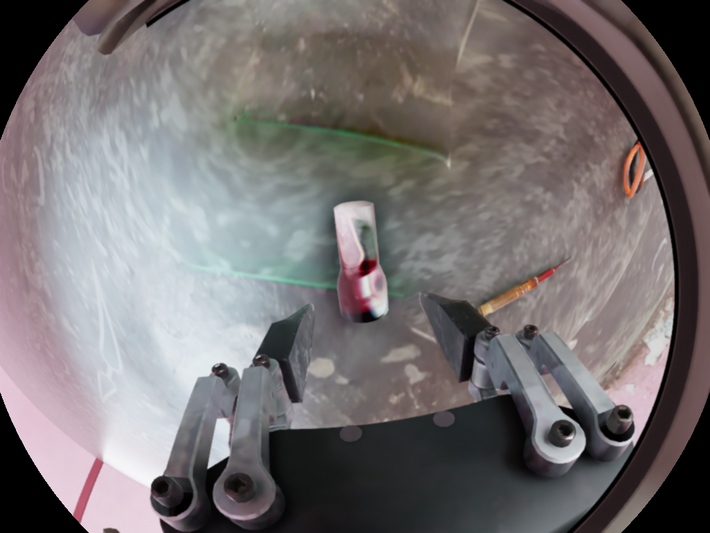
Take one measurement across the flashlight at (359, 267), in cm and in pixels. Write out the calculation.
Actual size ≈ 8.0 cm
Endpoints: (353, 201), (365, 322)
Size in pixels = √((365 - 353)² + (322 - 201)²) = 122 px
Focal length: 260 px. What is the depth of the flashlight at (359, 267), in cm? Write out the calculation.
Depth = focal length · actual size / size in pixels = 260 · 8.0 / 122 = 17.0 cm
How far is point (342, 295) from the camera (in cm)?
17.4
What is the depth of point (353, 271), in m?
0.166
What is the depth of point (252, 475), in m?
0.030
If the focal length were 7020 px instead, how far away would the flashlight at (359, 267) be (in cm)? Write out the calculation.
Depth = focal length · actual size / size in pixels = 7020 · 8.0 / 122 = 460.3 cm
